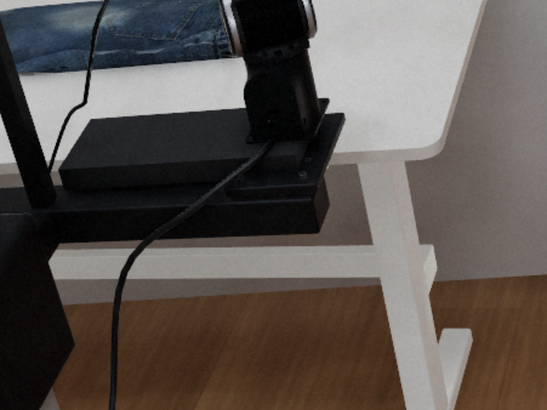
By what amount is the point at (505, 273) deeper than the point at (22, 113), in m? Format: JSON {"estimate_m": 1.10}
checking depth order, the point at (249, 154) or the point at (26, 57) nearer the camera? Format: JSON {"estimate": "point at (249, 154)"}
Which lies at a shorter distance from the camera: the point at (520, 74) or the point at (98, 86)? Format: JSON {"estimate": "point at (98, 86)"}
